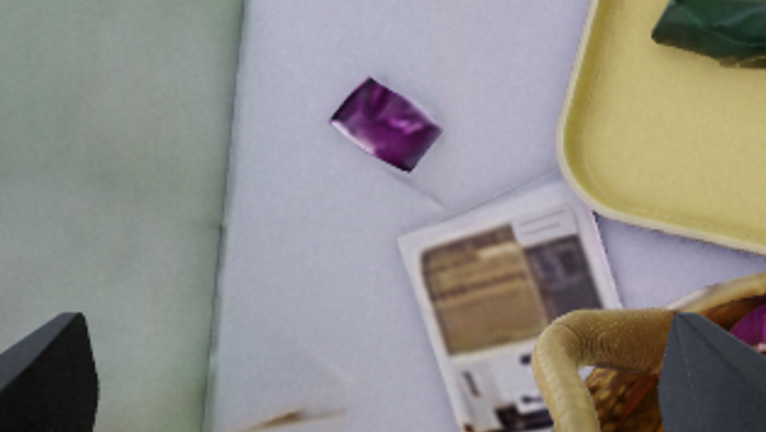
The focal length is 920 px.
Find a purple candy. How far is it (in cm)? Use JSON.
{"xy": [372, 118], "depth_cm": 50.6}
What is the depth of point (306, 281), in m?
0.513
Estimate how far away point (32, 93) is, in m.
0.388
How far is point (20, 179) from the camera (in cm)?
37.5
